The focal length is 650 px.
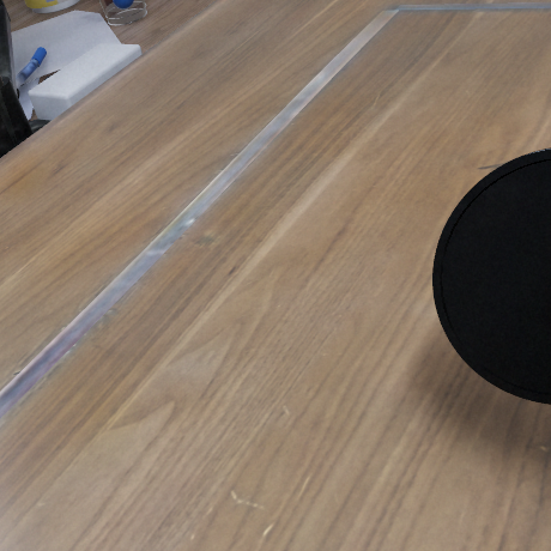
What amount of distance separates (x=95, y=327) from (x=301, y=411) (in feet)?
0.524

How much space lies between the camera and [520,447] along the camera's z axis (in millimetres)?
322

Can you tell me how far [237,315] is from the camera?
1.379 ft

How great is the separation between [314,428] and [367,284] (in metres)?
0.118

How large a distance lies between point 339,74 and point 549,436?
0.445 m

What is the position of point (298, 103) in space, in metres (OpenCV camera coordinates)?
(0.016, -0.152, 0.644)

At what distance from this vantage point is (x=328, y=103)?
635mm

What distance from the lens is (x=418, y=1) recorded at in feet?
2.585

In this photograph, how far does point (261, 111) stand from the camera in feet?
2.112

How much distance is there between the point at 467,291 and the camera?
0.270m

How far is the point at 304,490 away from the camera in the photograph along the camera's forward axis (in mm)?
312

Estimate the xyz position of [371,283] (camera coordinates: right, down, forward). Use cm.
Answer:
(5.7, 0.8, 42.9)

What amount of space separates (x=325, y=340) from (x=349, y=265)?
71mm

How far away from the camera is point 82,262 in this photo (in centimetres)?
49.1

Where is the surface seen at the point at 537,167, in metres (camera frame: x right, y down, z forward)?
(0.085, -0.034, 0.249)

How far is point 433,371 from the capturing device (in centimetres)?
36.5
